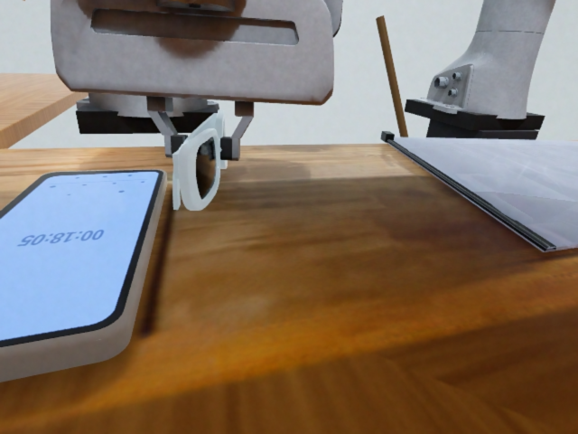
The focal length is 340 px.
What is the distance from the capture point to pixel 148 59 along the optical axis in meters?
0.243

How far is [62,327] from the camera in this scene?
121 millimetres

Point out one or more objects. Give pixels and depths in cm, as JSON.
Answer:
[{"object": "light gray rectangular sheet", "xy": [548, 218], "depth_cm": 25.7}, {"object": "white rectangular sunglasses", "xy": [193, 181], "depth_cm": 21.6}]

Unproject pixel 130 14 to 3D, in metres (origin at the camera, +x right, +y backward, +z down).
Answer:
(-0.109, -0.237, -0.139)

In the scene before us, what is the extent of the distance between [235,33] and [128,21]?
0.241 ft

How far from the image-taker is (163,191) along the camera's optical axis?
9.98 inches

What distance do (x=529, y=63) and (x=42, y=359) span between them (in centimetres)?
76.7

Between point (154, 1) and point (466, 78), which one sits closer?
point (154, 1)

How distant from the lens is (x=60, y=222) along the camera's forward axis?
0.189 metres

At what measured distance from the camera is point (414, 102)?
29.57 inches

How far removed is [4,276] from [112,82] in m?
0.159

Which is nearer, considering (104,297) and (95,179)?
(104,297)

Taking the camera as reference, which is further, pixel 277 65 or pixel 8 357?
pixel 277 65

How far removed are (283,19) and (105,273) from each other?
0.657ft

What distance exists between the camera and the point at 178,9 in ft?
0.770

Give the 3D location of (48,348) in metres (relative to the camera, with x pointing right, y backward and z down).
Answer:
(-0.080, -0.114, 0.044)

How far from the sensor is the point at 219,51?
24.4 cm

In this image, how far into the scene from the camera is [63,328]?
0.121 metres
